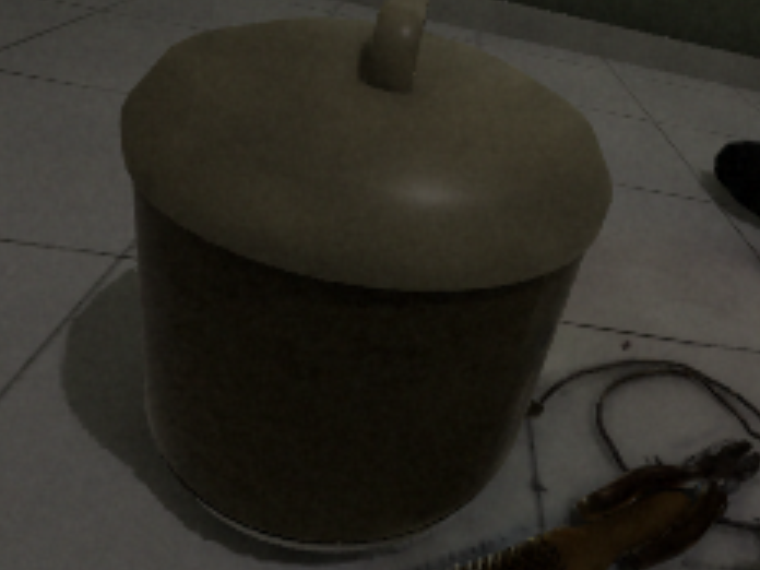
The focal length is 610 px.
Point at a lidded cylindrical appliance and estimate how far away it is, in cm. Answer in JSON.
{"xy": [368, 175], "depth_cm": 25.8}
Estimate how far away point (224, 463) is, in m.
0.336
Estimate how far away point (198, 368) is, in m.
0.313
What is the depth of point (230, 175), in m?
0.258
